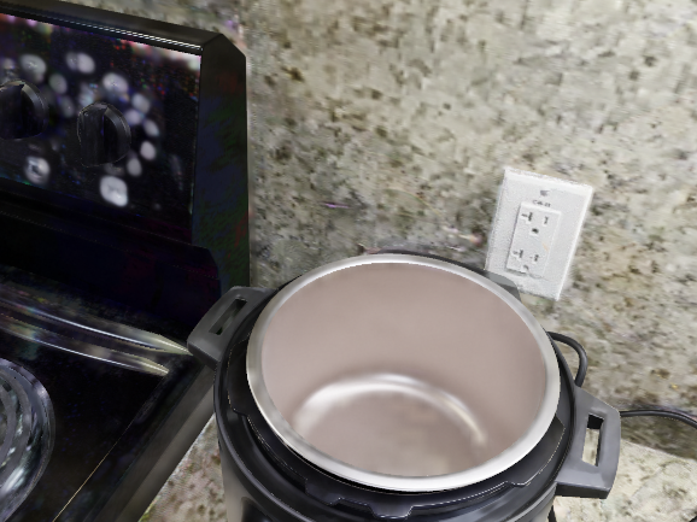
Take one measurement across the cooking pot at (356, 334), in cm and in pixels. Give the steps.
Physical span ≈ 19.4 cm
Edges: (247, 374), (559, 374)
Span in the image = 559 - 247 = 312 px
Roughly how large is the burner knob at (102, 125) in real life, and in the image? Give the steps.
Physical span ≈ 4.4 cm
Edges: (100, 102), (107, 162)
Span in the image = sqrt((107 - 100)^2 + (162 - 102)^2) = 60 px
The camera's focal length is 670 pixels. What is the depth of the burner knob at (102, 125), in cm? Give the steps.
Distance = focal length * physical span / span in the image = 670 * 4.4 / 60 = 49.1 cm
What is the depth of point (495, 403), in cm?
51.9
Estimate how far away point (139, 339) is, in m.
0.609
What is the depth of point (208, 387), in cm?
62.2
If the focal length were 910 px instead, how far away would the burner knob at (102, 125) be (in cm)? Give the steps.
Distance = focal length * physical span / span in the image = 910 * 4.4 / 60 = 66.7 cm
